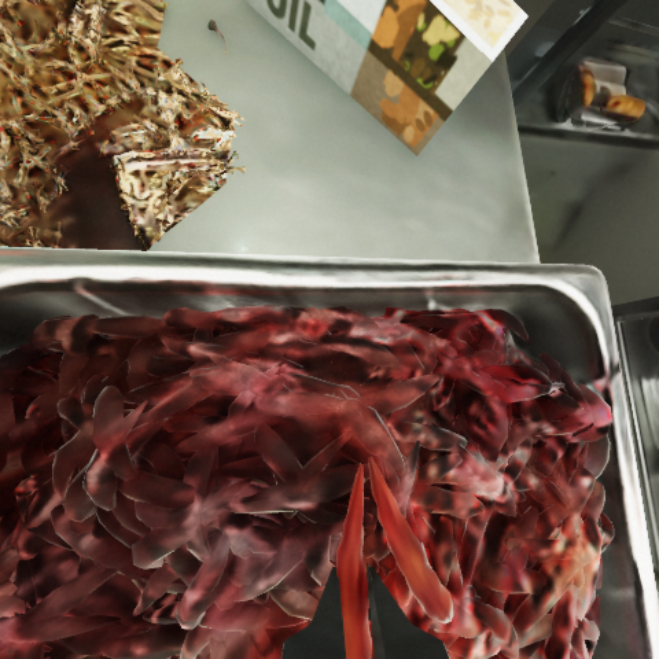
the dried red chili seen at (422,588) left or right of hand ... right
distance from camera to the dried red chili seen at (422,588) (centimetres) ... 11
